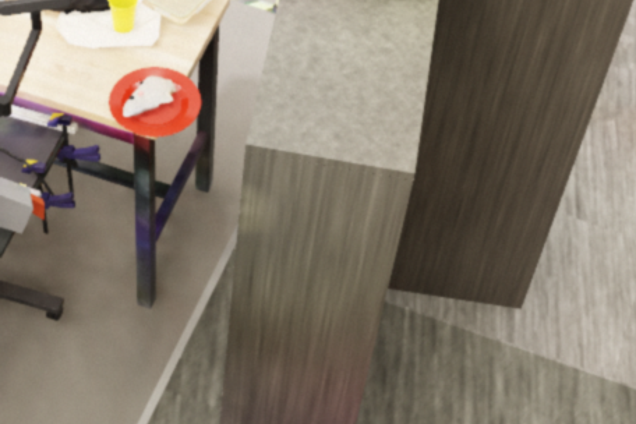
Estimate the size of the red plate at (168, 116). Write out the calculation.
Real size ≈ 26.1 cm
Edge pixels: (108, 101), (200, 101)
Size in the image = 200 - 108 = 92 px
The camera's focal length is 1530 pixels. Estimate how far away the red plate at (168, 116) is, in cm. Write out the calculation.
Depth = focal length * real size / size in the image = 1530 * 26.1 / 92 = 434.1 cm
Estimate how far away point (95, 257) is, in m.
5.234
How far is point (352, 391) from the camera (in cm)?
403.7
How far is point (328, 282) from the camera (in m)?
3.654
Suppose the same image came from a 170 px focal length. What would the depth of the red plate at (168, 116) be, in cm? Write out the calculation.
Depth = focal length * real size / size in the image = 170 * 26.1 / 92 = 48.2 cm
